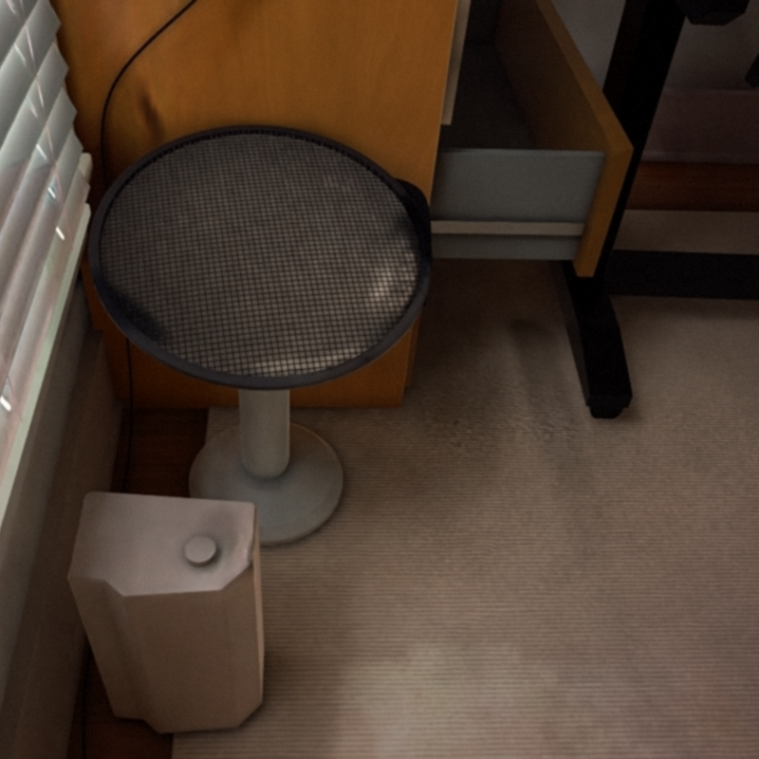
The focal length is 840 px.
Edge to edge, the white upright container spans 0.18 meters.
